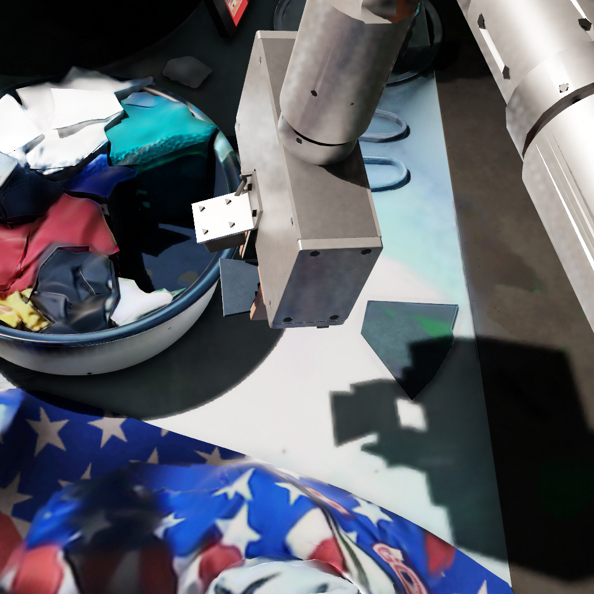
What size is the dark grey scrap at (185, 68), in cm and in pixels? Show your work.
Actual size: about 4.1 cm
Opposite edges: (167, 62), (207, 77)
Size in pixels = sqrt((207 - 167)^2 + (77 - 62)^2) = 43 px
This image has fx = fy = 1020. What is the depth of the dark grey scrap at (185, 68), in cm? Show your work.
Depth = focal length * actual size / size in pixels = 1020 * 4.1 / 43 = 97.3 cm
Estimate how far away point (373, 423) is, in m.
0.774
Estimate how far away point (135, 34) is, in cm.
94.3
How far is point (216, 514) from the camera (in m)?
0.691
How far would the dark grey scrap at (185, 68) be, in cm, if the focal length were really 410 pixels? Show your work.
Depth = focal length * actual size / size in pixels = 410 * 4.1 / 43 = 39.1 cm
